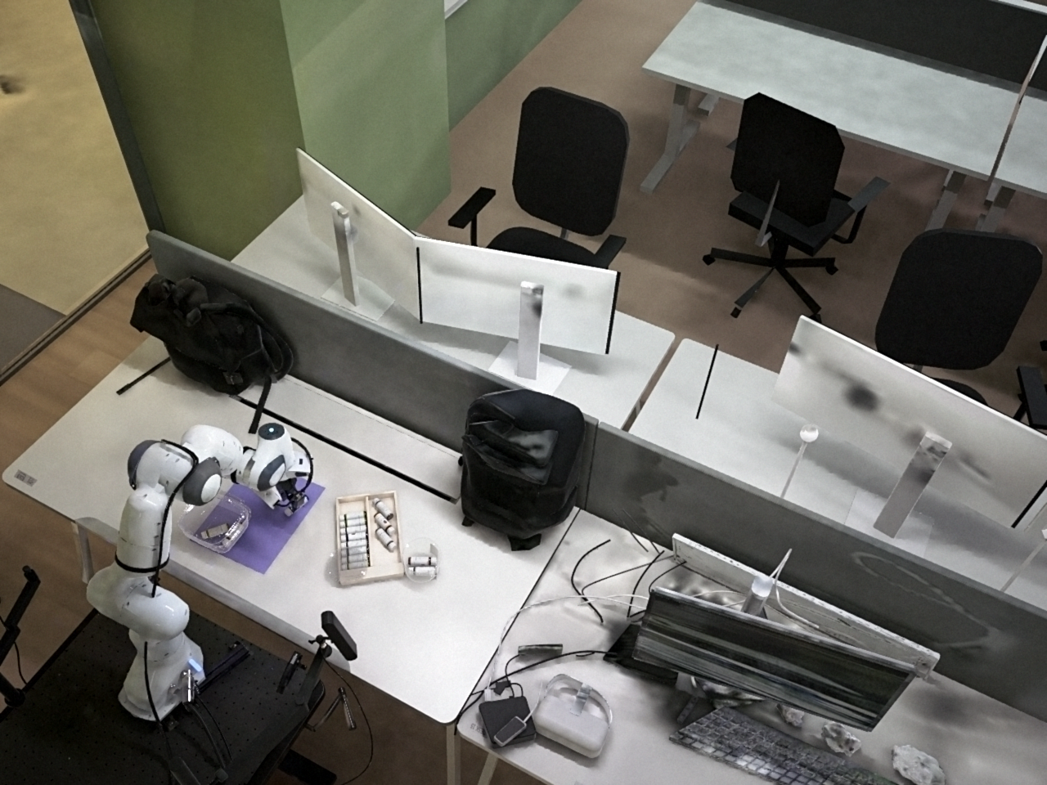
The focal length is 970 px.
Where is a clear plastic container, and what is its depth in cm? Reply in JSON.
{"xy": [206, 531], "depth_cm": 278.0}
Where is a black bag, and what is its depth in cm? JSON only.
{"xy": [216, 332], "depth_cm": 298.7}
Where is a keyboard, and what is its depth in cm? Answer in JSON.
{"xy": [712, 737], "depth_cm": 248.9}
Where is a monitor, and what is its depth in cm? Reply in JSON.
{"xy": [850, 688], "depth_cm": 229.2}
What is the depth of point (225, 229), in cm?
437.0
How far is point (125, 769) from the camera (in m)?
2.384
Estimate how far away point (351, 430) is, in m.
3.104
